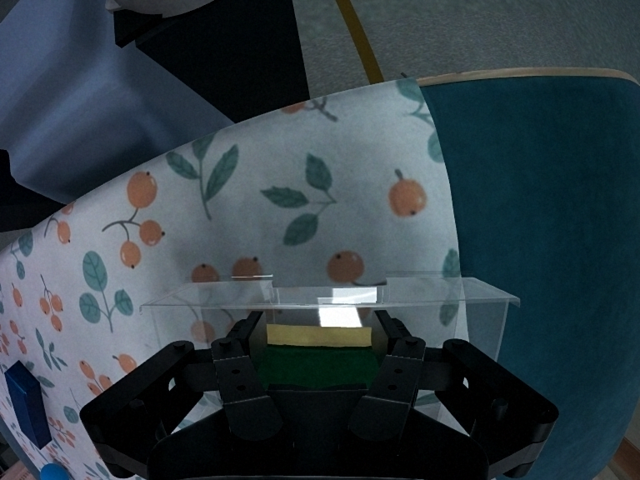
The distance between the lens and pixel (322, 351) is 15.7 cm.
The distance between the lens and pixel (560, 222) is 18.1 cm.
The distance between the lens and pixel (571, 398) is 20.6 cm.
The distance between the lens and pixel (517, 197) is 18.0 cm.
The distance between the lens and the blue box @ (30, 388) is 20.4 cm.
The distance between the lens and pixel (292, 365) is 15.9 cm.
